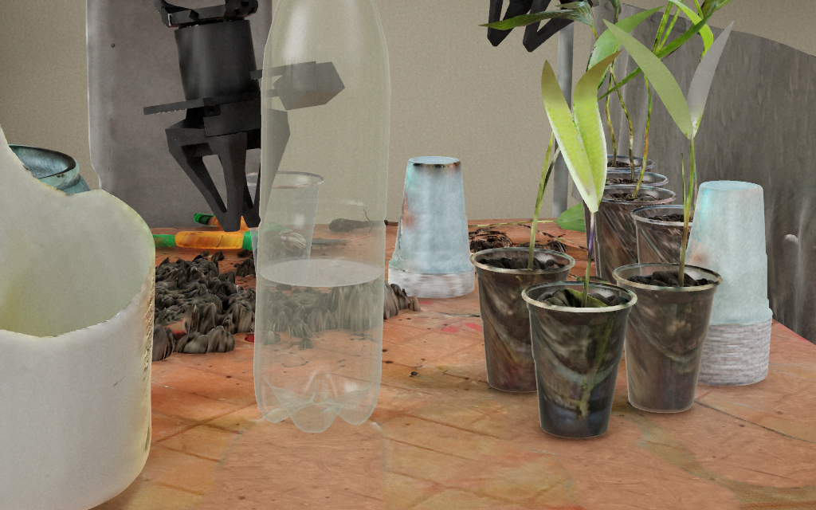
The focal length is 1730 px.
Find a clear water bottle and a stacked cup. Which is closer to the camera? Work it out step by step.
Clear water bottle: pixel (326, 138), depth ≈ 104.5 cm
Stacked cup: pixel (429, 209), depth ≈ 143.3 cm
Depths: 104.5 < 143.3
Answer: clear water bottle
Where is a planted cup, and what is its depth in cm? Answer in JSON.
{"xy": [582, 405], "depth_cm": 108.7}
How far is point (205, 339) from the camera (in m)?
1.27
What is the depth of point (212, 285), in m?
1.41
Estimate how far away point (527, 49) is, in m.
1.50
